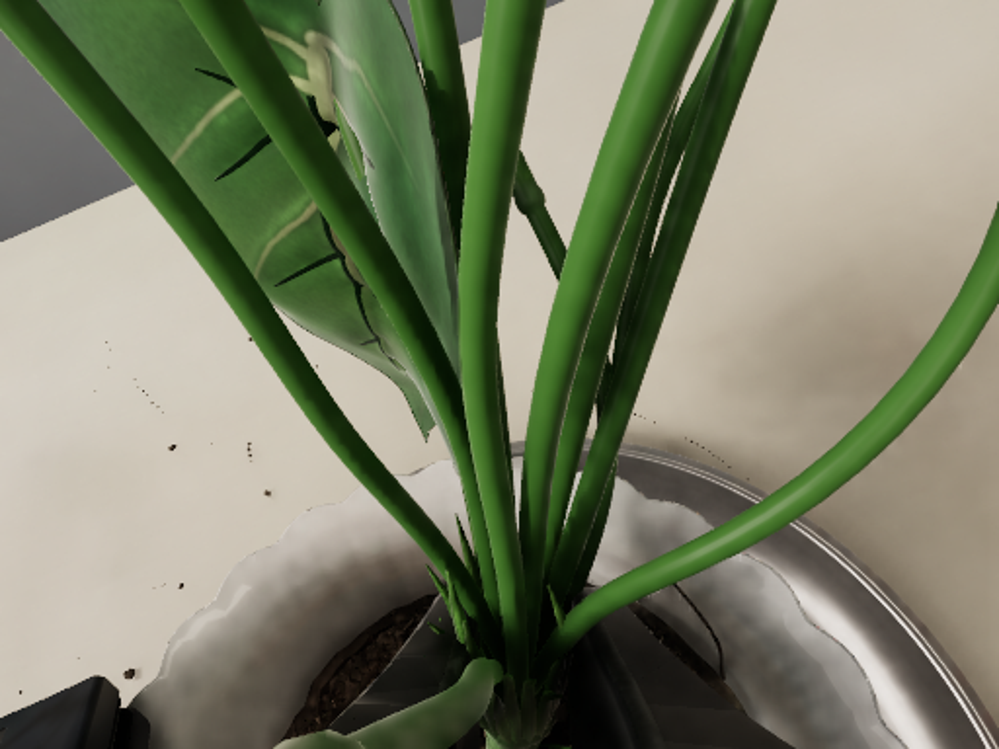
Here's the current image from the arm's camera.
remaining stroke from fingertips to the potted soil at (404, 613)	3.3 cm
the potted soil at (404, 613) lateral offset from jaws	left: 2.4 cm
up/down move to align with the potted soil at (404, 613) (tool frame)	down: 1.4 cm
